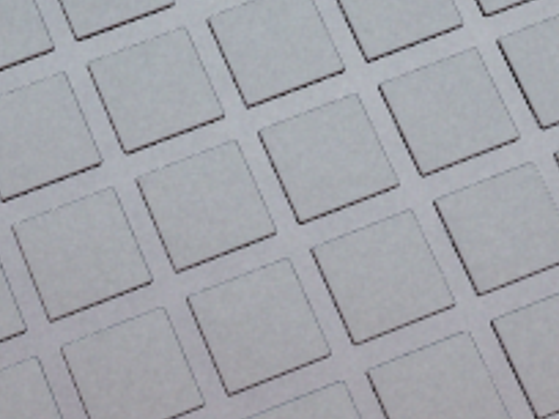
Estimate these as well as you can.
So how far away from us is the spot at (294, 160) in this picture?
A. 24.4 cm B. 13.8 cm
A
From where this photo was taken, how far away is the spot at (119, 214)?
A. 230.9 cm B. 50.7 cm C. 23.8 cm D. 108.2 cm
C
The spot at (420, 362) is less than 10 cm from camera, true?
A. No B. Yes
A
Tell me how far into the scene the spot at (343, 1) sits, measured from the camera.
A. 25.3 cm B. 106.6 cm C. 51.9 cm
A
is the spot at (491, 42) closer than 20 cm to the camera
A. Yes B. No
B
Along the viewing direction, how far away is the spot at (9, 75)?
A. 24.3 cm B. 34.4 cm C. 68.5 cm D. 48.5 cm
A
